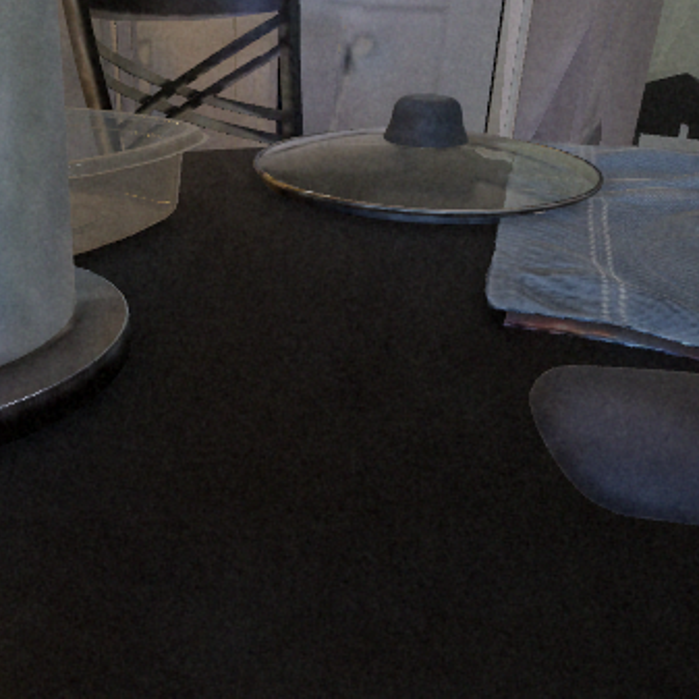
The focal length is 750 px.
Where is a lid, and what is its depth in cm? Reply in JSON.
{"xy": [409, 158], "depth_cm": 53.6}
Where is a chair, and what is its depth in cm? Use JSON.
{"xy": [148, 3], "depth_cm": 122.4}
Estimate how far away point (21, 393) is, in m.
0.260
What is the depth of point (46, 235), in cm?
28.0
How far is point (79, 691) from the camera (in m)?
0.173
